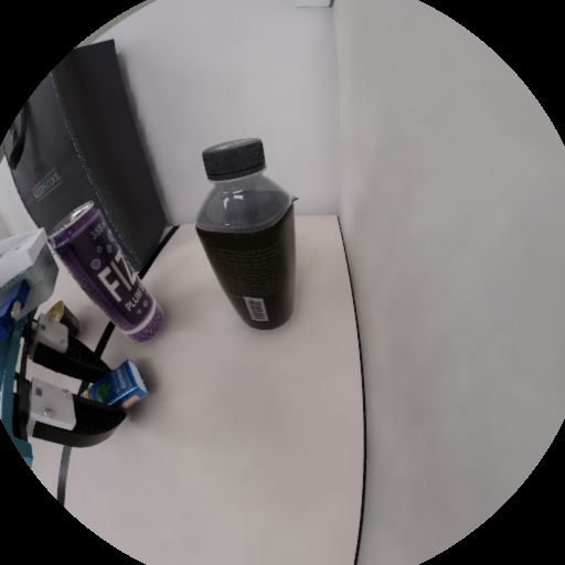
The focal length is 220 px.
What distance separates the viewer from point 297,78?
19.8 cm

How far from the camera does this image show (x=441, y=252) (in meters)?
0.06

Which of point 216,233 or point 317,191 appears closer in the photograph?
point 216,233

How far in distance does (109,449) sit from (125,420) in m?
0.04

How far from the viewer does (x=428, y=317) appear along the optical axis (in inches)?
2.89

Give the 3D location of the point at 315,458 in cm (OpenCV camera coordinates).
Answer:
(2.5, 13.4, 12.5)

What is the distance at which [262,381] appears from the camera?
0.577 feet

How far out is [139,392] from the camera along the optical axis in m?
0.14

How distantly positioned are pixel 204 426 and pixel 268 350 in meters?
0.09

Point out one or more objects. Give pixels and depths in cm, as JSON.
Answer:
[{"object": "slim purple drink can", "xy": [87, 241], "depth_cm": 12.0}, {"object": "blue box", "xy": [130, 385], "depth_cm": 14.1}]

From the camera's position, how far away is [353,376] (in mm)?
170

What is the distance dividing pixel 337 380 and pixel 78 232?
0.805ft

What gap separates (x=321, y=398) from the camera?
160 millimetres

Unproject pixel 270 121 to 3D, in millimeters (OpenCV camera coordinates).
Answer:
(-17, -229, 250)

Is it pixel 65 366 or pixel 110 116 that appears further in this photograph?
pixel 110 116

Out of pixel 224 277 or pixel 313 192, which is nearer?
pixel 224 277

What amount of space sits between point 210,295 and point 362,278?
175 millimetres

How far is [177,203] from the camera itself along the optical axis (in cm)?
35.8
